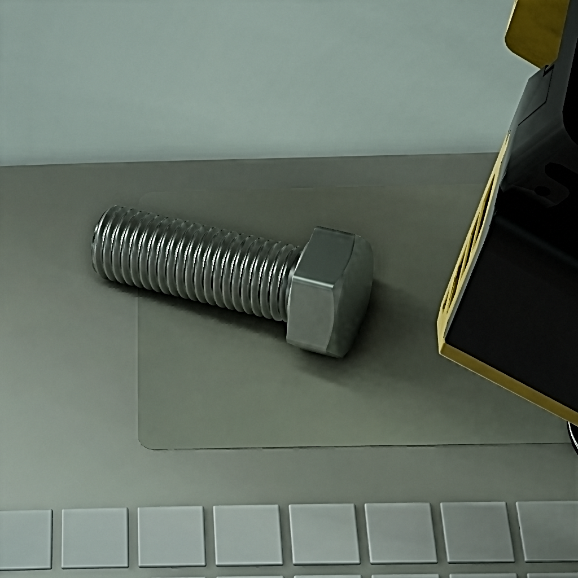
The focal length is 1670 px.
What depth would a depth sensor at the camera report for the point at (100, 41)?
49.5 cm
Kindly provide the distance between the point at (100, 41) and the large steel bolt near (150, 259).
10.6 cm
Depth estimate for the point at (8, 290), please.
42.9 cm
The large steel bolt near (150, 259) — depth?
41.5 cm
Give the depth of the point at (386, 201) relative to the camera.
44.5 cm
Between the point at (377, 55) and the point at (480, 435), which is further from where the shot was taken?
The point at (377, 55)
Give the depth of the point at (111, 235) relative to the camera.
41.9 cm
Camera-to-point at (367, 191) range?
44.7 cm
